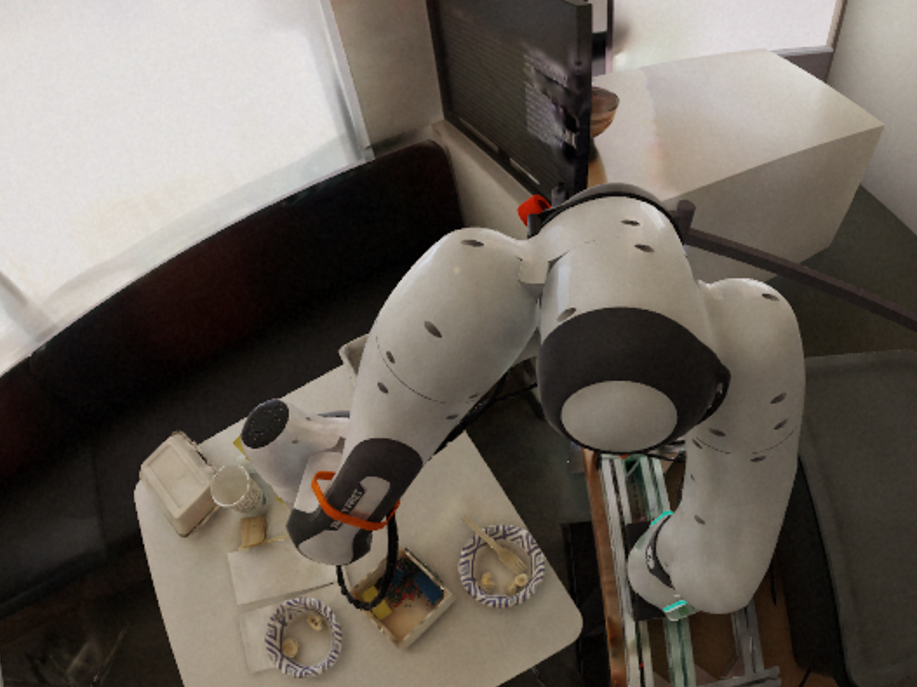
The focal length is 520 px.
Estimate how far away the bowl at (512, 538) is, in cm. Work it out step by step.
True size ≈ 15.0 cm
Opposite edges: (462, 585), (539, 547)
Size in pixels = √((539 − 462)² + (585 − 547)²) = 86 px
Depth = focal length × true size / size in pixels = 520 × 15.0 / 86 = 90.7 cm
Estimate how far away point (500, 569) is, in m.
0.904
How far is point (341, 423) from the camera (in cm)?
59.9
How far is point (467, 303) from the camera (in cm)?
32.0
